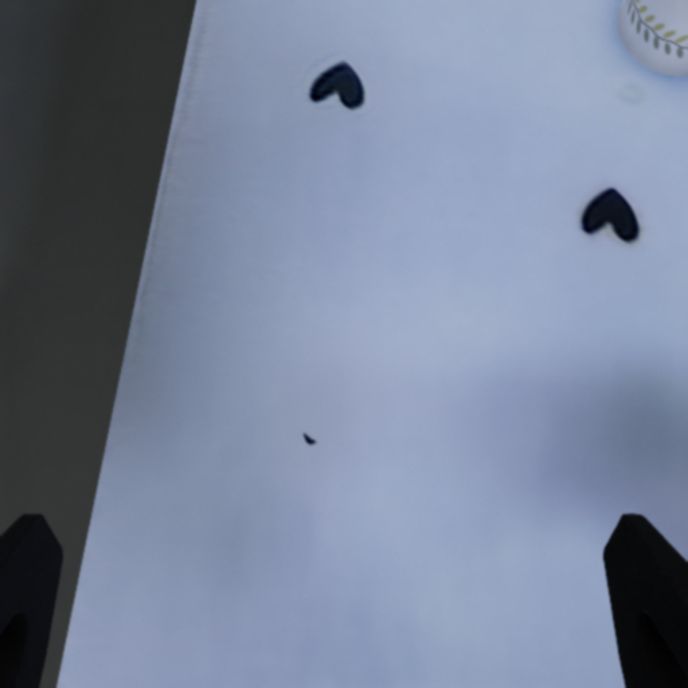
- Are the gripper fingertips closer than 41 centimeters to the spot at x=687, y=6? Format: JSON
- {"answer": true}
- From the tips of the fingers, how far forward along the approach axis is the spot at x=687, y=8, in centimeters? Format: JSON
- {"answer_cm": 27.8}
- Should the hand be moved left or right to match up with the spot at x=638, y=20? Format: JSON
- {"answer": "right"}
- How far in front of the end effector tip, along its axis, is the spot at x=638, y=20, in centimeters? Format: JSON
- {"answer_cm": 30.2}
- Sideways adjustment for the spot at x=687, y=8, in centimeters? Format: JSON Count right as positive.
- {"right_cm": 16.7}
